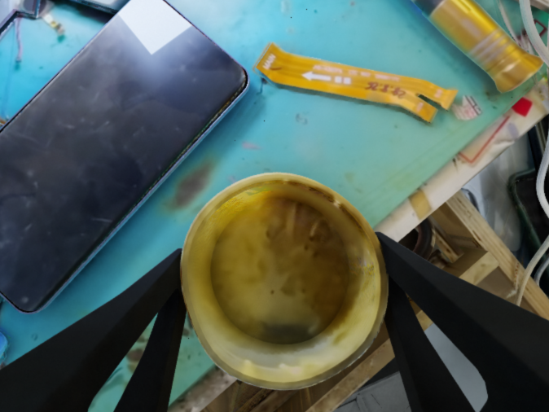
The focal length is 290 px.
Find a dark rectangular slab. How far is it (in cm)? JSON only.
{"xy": [193, 146], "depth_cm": 14.7}
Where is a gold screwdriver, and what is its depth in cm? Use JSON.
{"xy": [514, 67], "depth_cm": 14.0}
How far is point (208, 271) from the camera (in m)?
0.122
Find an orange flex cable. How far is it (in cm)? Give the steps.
Pixel: (379, 85)
Edges: (261, 58), (450, 107)
Span in the image = √((450 − 261)² + (107 − 58)²) = 195 px
True span ≈ 10.3 cm
Depth = focal length × true span / span in the image = 290 × 10.3 / 195 = 15.3 cm
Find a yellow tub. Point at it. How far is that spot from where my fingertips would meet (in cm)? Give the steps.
Where the fingertips would meet: at (278, 252), depth ≈ 11.5 cm
Yellow tub: at (265, 269), depth ≈ 12.7 cm
Forward = object depth − fingertip depth = 12.7 − 11.5 = 1.2 cm
Right of the fingertips ≈ -0.6 cm
Down from the fingertips ≈ 1.0 cm
Straight-line distance = √(forward² + right² + down²) = √(1.2² + (-0.6)² + 1.0²) = 1.7 cm
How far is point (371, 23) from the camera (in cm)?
16.2
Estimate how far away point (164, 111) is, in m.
0.147
